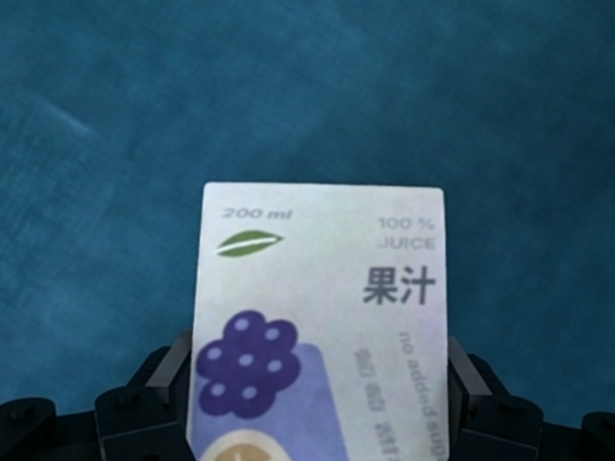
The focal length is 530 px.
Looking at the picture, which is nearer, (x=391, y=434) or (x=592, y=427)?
(x=592, y=427)

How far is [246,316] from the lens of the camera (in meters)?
0.129

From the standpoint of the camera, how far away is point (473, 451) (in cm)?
8.1

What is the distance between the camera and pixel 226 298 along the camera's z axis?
5.13 inches

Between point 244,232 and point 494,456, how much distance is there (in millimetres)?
79

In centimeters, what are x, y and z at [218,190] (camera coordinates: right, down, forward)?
(-2.3, -1.0, 13.9)

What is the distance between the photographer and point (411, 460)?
4.67 inches

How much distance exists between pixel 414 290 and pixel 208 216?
0.055 meters

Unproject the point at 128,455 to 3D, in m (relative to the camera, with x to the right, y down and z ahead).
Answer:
(-0.027, 0.034, 0.079)

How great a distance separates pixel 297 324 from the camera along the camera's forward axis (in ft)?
0.419

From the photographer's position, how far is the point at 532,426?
0.319ft

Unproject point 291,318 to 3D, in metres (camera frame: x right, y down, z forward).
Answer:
(-0.004, 0.021, 0.128)

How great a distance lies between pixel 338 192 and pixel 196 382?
59 mm

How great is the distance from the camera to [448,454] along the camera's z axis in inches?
4.71

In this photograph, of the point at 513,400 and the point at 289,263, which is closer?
the point at 513,400

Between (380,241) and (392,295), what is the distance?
14 mm

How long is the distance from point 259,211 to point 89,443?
66 millimetres

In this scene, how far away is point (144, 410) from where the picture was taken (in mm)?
101

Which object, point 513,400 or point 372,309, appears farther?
point 372,309

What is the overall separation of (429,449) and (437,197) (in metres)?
0.062

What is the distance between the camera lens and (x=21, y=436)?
0.092 meters
